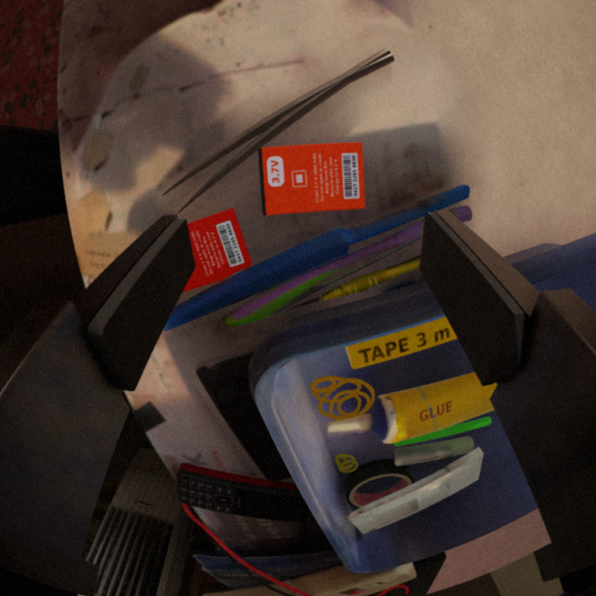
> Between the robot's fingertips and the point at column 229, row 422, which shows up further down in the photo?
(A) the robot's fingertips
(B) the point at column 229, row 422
B
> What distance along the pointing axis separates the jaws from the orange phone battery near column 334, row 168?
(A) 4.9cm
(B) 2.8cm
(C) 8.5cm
C
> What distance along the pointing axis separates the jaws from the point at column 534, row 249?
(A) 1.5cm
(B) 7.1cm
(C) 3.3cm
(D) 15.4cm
B
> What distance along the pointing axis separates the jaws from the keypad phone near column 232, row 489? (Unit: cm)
1.6cm
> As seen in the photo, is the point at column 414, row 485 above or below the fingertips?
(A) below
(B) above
A
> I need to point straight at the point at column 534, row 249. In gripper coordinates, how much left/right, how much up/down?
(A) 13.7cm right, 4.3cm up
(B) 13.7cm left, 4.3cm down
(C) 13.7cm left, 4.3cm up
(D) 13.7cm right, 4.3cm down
D
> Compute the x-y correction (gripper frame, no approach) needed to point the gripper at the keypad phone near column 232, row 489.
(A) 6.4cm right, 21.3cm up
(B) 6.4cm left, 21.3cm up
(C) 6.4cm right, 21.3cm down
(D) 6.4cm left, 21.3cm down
D
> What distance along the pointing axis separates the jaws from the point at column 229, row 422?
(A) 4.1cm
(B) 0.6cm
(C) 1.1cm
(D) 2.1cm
A
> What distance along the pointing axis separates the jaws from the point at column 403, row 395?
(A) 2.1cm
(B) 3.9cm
B
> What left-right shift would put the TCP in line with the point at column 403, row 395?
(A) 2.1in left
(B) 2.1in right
B
